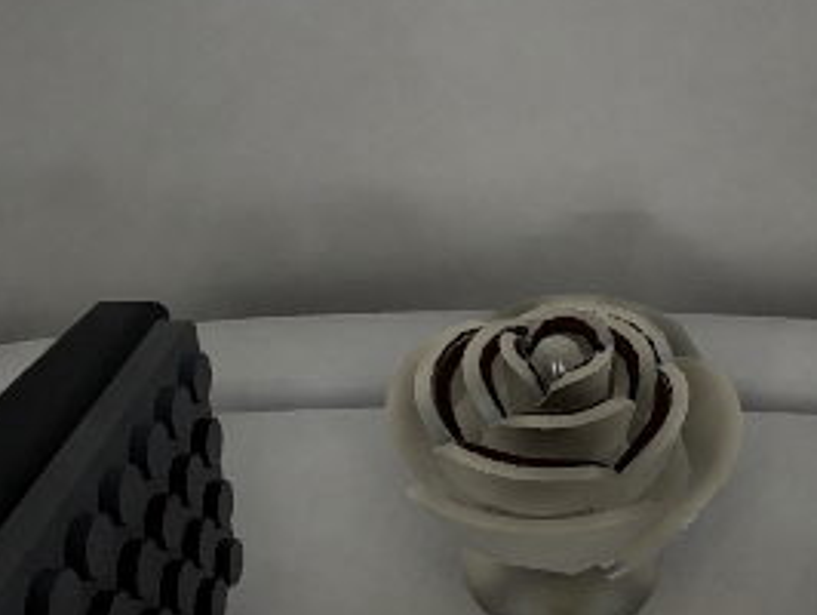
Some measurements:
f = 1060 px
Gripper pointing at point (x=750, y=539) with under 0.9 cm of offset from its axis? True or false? False
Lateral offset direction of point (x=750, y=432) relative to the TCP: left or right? Right
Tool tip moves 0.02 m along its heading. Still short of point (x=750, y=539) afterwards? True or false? False
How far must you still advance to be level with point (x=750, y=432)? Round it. ~0.02 m
